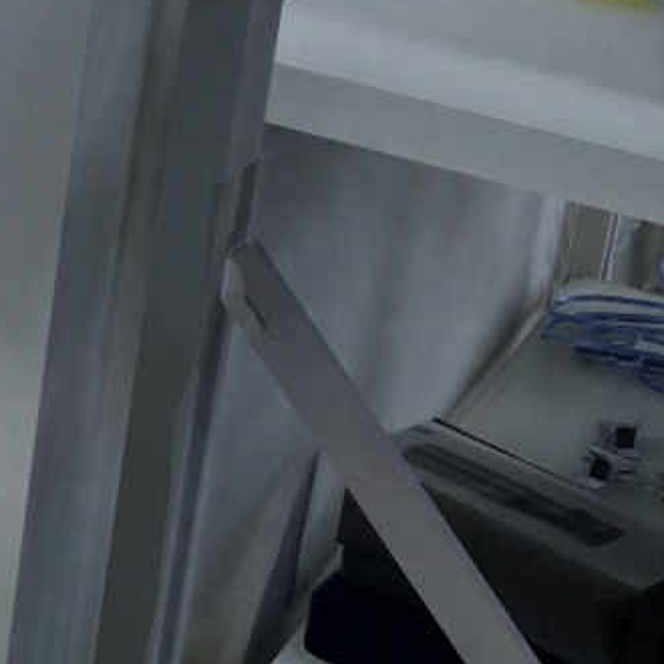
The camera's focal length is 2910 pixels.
the light grey clip assembly at (616, 441) depth estimate:
2.18 m.
pixel (646, 648) camera range:
1.72 m.
Distance (pixel (646, 648), the light grey clip assembly at (616, 441)):
0.47 m.
pixel (534, 473) z distance from camera:
1.81 m.
pixel (576, 618) distance from lens:
1.72 m.
pixel (383, 560) distance to camera:
1.81 m.
